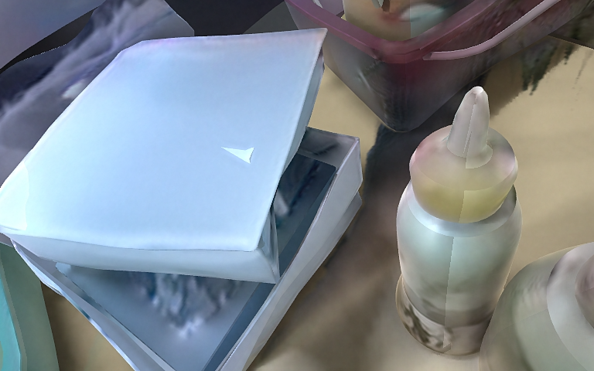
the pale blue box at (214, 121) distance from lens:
0.16 m.
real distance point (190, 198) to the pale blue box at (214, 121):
0.04 m.
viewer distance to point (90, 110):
0.19 m.
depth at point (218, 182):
0.14 m.
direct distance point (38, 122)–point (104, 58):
0.05 m.
